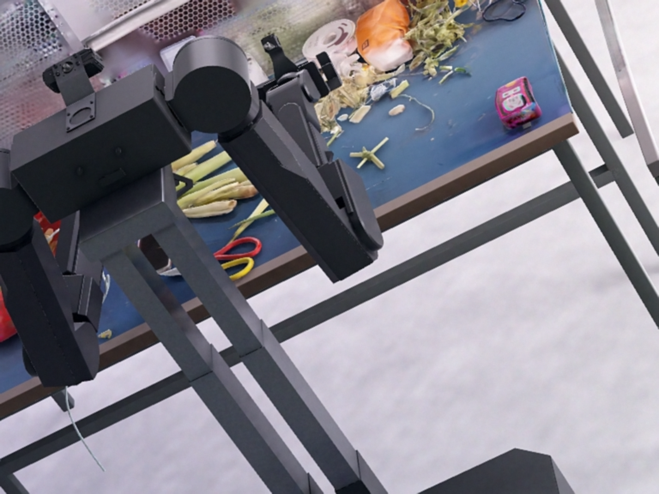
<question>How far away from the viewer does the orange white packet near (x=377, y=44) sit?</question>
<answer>4.52 metres</answer>
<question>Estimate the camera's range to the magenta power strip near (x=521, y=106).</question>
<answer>4.16 metres</answer>
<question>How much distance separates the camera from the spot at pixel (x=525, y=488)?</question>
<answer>4.37 metres</answer>
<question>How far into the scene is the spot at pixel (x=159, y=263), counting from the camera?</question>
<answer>4.41 metres</answer>
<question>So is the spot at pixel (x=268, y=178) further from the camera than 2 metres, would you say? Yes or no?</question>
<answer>yes</answer>
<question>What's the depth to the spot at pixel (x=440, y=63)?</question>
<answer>4.46 metres</answer>
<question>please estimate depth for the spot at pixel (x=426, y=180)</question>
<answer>4.20 metres</answer>
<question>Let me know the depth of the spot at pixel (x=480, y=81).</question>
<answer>4.35 metres</answer>
